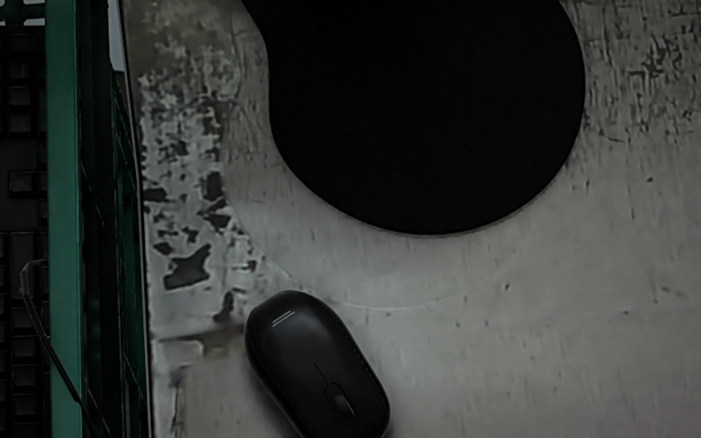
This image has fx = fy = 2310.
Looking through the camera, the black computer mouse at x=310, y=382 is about 1.29 meters away.
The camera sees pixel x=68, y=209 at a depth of 1.27 meters.
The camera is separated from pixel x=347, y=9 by 1.40 meters.
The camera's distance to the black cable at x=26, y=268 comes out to 1.31 meters.
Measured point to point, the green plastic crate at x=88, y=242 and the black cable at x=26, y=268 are 0.12 meters apart.
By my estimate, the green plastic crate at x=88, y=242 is 1.43 meters from the camera.
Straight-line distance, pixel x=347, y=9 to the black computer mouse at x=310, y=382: 0.25 meters.
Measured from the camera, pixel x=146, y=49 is 1.40 meters away.
